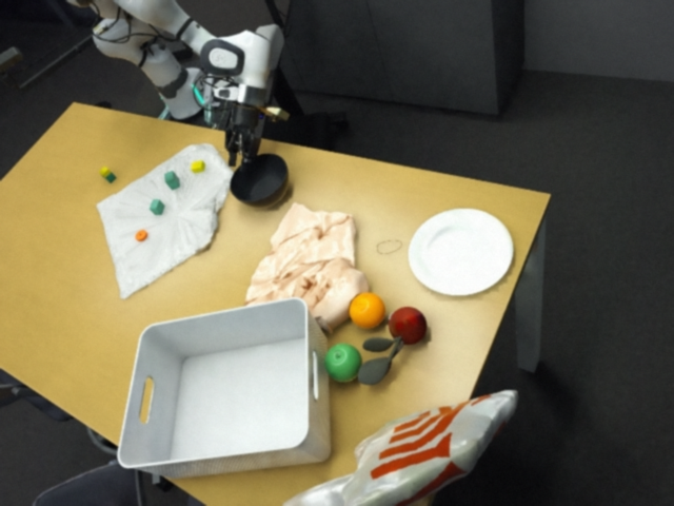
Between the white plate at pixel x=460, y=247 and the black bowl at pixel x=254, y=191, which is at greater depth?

The black bowl is the farther one.

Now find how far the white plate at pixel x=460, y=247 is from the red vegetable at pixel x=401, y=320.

My estimate is 0.8 ft.

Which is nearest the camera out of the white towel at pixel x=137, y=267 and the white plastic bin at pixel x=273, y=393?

Pretty sure it's the white plastic bin.

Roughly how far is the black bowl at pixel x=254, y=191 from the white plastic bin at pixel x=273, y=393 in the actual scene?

Straight line: 2.0 ft.

